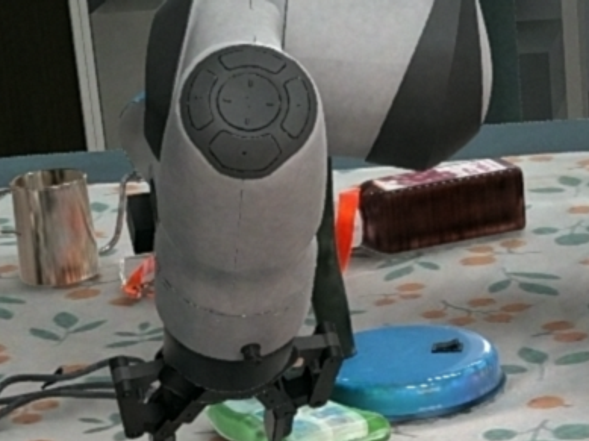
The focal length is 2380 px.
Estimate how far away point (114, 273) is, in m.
2.037
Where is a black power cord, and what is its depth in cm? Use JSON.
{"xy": [28, 397], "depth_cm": 169.3}
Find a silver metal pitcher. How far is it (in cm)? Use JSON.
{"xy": [55, 228], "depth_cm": 199.6}
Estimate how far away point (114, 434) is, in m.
1.654
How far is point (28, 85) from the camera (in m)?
3.312
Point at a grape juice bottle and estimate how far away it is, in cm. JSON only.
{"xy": [450, 212], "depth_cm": 199.2}
